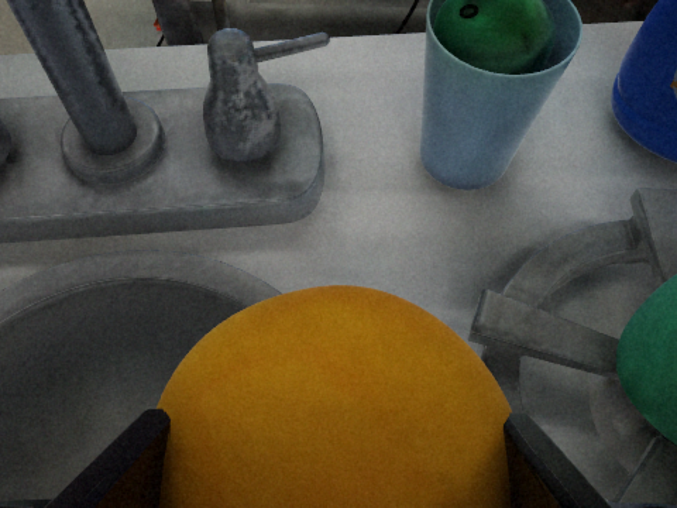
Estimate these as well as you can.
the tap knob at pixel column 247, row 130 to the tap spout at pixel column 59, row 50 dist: 2.4 inches.
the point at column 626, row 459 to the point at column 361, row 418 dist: 5.9 inches.
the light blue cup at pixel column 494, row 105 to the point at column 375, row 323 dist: 5.0 inches.
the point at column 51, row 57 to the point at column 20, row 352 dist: 4.3 inches.
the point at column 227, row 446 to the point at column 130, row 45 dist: 61.8 inches.
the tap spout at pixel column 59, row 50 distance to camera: 7.1 inches.
